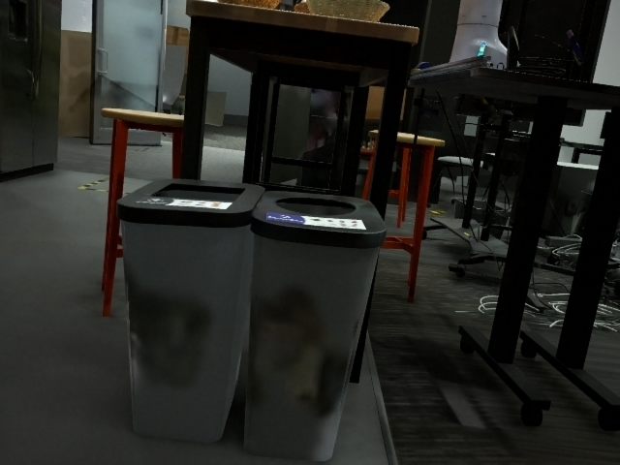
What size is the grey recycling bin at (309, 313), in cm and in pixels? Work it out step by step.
Physical size ≈ 65.8 cm
Opposite edges: (299, 460), (321, 194)
Size in the image = √((321 − 299)² + (460 − 194)²) = 267 px
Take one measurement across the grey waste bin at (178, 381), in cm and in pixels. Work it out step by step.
Physical size ≈ 64.8 cm
Opposite edges: (162, 436), (192, 179)
Size in the image = √((192 − 162)² + (436 − 179)²) = 259 px
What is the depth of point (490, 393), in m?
1.702
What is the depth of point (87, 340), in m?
1.719
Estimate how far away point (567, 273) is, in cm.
282.9
